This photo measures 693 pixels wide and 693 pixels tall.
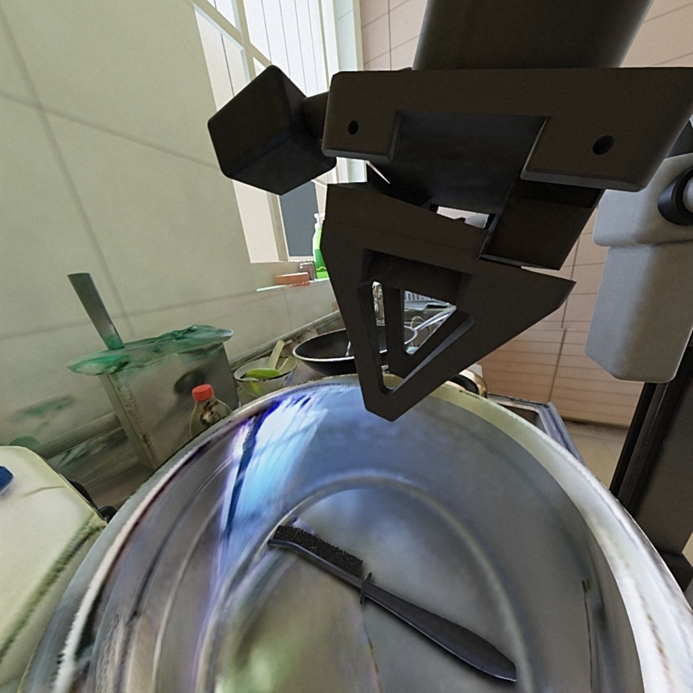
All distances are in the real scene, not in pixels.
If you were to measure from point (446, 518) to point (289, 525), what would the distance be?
18.2 cm

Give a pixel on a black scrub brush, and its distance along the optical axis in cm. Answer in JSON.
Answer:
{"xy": [472, 650], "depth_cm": 16.8}

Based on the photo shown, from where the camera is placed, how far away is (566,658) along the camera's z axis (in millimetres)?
134

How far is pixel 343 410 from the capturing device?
298 millimetres

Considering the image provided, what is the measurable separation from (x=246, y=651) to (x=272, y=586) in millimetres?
41

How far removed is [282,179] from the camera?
119 mm

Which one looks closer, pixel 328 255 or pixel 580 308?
pixel 328 255

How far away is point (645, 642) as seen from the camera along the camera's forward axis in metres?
0.084

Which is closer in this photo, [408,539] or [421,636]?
[421,636]

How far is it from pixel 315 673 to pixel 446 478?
7.50 inches

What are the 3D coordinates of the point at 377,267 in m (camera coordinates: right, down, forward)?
(0.010, -0.025, 0.074)

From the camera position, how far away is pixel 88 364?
29.6 cm

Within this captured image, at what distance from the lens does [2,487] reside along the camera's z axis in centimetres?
17.1

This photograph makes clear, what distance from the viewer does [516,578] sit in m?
0.197

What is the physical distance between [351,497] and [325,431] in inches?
3.60

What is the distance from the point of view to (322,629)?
194mm

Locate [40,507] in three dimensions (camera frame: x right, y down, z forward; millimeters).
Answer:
(-209, 111, 160)
